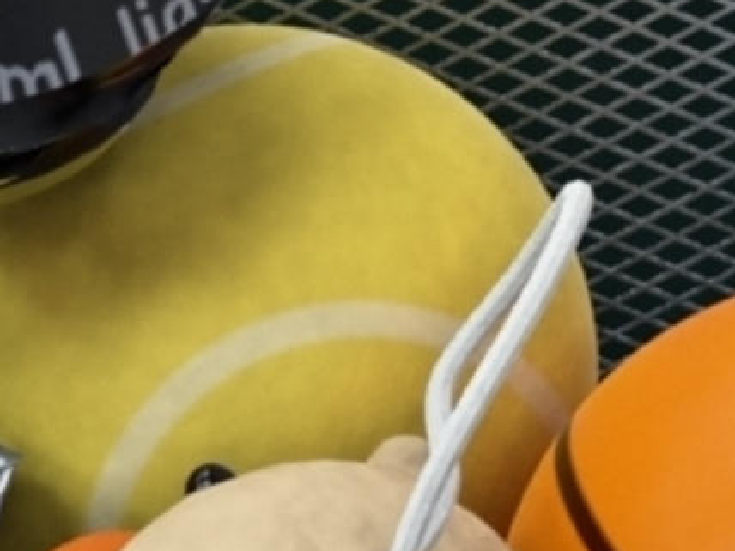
Prompt: how about the surface at x=361, y=496, is it farther than 200 mm from the camera
Reply YES or NO.
Response: YES

Prompt: How far is the surface at x=40, y=224 from where the picture was taken? [mm] Number only.
Response: 495

Prompt: When you look at this picture and think about how far things are from the camera, which would you say is nearer, the surface at x=543, y=333 or the surface at x=497, y=54?
Response: surface at x=543, y=333

Prompt: Find the distance between the surface at x=85, y=309 and the camera. [mm] Number only.
Response: 490

Prompt: In three-dimensional space, how far apart are the surface at x=723, y=157 and the surface at x=40, y=224? [mm] Number only.
Response: 104

Prompt: depth of the surface at x=723, y=157
[mm] Number only.
Response: 579

Prompt: distance camera the surface at x=315, y=318
[mm] Number only.
Response: 488

